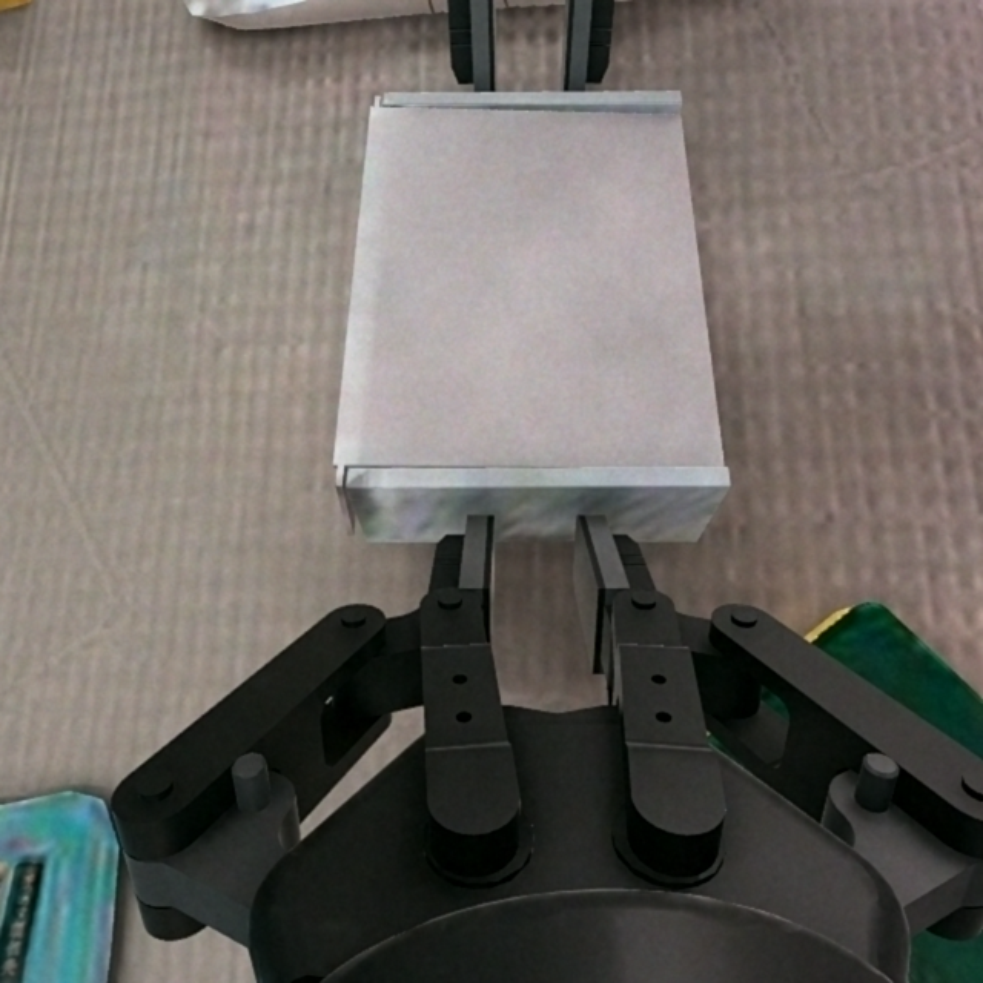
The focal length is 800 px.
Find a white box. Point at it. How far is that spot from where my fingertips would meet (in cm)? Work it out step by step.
Where the fingertips would meet: pixel (535, 561), depth ≈ 19.7 cm
White box: pixel (578, 261), depth ≈ 21.8 cm
Ahead = object depth - fingertip depth = 21.8 - 19.7 = 2.1 cm
Right of the fingertips ≈ 1.3 cm
Down from the fingertips ≈ -8.0 cm
Straight-line distance = sqrt(ahead^2 + right^2 + down^2) = sqrt(2.1^2 + 1.3^2 + (-8.0)^2) = 8.4 cm
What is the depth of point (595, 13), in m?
0.236
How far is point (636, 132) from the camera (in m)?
0.238
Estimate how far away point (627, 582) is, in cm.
16.7
